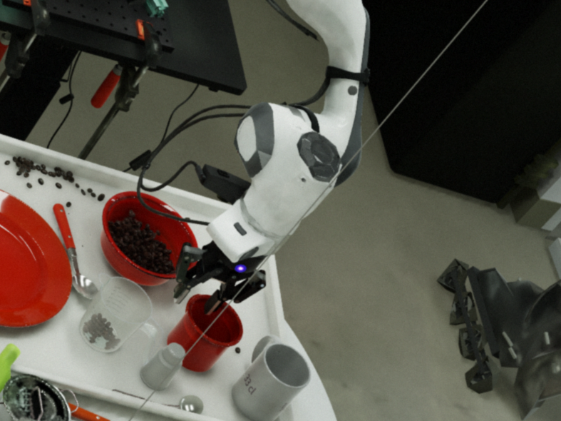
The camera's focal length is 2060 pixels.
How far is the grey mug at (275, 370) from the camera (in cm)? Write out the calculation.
True span ≈ 12.2 cm
Endpoints: (241, 413), (294, 348)
Apparent span = √((294 − 241)² + (413 − 348)²) = 84 px
Distance = focal length × true span / apparent span = 2060 × 12.2 / 84 = 299.2 cm
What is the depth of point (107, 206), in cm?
307.4
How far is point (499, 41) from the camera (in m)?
4.621
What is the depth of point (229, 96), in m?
4.773
